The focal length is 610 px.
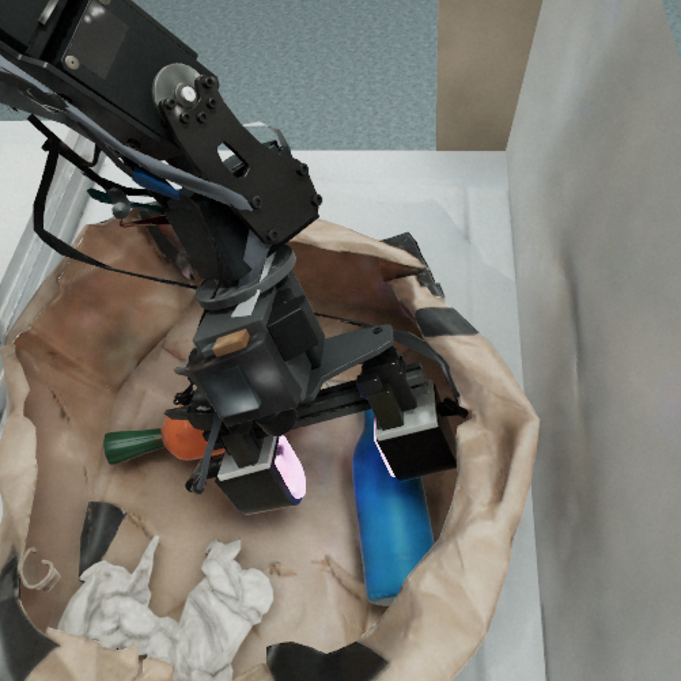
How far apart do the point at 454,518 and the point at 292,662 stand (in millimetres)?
72

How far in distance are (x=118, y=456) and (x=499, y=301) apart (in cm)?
23.2

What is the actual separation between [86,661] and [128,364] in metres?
0.173

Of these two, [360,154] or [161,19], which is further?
[161,19]

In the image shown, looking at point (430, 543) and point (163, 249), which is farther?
point (163, 249)

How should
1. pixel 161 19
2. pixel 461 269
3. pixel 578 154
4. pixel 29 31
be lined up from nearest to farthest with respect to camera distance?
pixel 29 31
pixel 578 154
pixel 461 269
pixel 161 19

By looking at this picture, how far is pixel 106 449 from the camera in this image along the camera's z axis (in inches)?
12.03

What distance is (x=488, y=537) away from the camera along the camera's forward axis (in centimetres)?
21.0

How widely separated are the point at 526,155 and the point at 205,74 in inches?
9.07

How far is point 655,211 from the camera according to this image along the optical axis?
18.6 cm

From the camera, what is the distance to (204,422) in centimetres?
25.3

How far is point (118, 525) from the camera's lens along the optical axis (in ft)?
1.021

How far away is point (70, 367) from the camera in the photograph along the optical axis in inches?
12.21

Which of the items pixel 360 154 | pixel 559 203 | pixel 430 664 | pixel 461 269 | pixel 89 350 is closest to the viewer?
pixel 430 664

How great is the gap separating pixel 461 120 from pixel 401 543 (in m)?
0.279

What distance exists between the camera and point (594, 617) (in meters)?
0.220

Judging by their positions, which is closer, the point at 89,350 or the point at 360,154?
the point at 89,350

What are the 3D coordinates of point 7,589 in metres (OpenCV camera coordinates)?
(-0.127, 0.095, 0.224)

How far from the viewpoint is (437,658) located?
0.200 meters

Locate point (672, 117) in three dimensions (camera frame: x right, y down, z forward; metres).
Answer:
(0.090, -0.061, 0.178)

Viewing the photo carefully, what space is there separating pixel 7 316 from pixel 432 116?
135.7 cm

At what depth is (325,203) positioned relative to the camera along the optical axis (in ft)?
1.381

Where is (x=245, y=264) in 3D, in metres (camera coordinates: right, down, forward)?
(-0.034, -0.027, 0.213)
